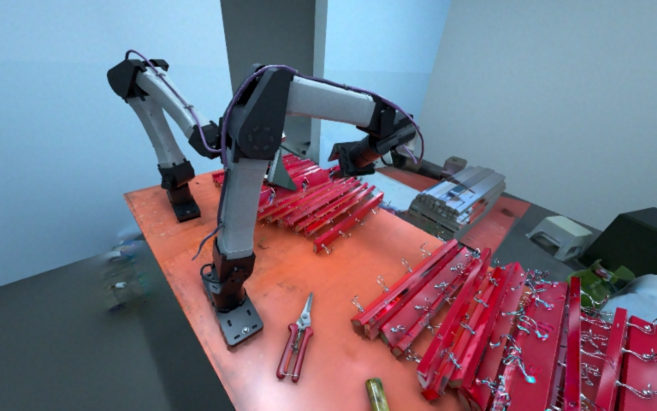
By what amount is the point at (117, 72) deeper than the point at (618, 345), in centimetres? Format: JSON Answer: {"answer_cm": 14.0}
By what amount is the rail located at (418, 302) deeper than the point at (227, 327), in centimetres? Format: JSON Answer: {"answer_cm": 8.0}
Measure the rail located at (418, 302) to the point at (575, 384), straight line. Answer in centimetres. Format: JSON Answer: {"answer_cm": 25.4}
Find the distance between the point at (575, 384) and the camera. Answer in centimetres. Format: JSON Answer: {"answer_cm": 34.7}
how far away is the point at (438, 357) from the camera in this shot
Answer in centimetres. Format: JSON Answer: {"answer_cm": 41.9}
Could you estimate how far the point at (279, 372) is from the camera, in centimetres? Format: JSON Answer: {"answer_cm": 41.9}
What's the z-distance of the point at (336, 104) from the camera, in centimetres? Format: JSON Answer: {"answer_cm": 39.4}
